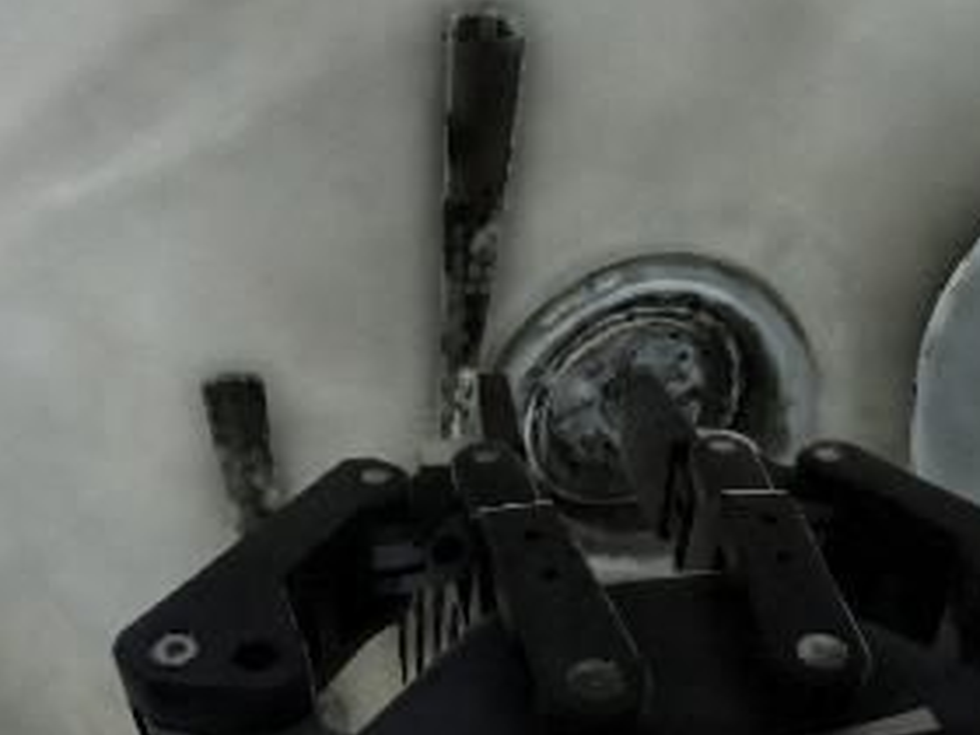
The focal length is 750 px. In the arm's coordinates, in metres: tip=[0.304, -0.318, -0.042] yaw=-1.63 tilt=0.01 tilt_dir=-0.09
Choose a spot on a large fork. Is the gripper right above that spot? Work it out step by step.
Large fork: at (477, 190)
Where the gripper would land: (536, 344)
Error right in the image ≈ -0.018 m
Error up in the image ≈ 0.046 m
Image right, in the arm's axes = (cos(yaw), sin(yaw)) = (cos(-1.63), sin(-1.63)) = (-0.059, -0.998)
Image up, in the arm's axes = (-sin(yaw), cos(yaw)) = (0.998, -0.059)
Move = error right × image right + error up × image up = -0.018 × (-0.059, -0.998) + 0.046 × (0.998, -0.059) = (0.047, 0.015) m
New position = tip + move = (0.304, -0.318) + (0.047, 0.015) = (0.351, -0.303) m
Distance to move = √(0.047² + 0.015²) = 0.049 m
Lined up (within 0.02 m)? 0.049 ≥ 0.02, so no
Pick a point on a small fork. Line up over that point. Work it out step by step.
Small fork: at (222, 397)
Where the gripper would land: (536, 344)
Error right in the image ≈ -0.092 m
Error up in the image ≈ -0.013 m
Image right, in the arm's axes = (cos(yaw), sin(yaw)) = (cos(-1.63), sin(-1.63)) = (-0.059, -0.998)
Image up, in the arm's axes = (-sin(yaw), cos(yaw)) = (0.998, -0.059)
Move = error right × image right + error up × image up = -0.092 × (-0.059, -0.998) + (-0.013) × (0.998, -0.059) = (-0.008, 0.093) m
New position = tip + move = (0.304, -0.318) + (-0.008, 0.093) = (0.296, -0.225) m
Distance to move = √((-0.008)² + 0.093²) = 0.093 m
Lined up before moving (within 0.02 m)? 0.093 ≥ 0.02, so no
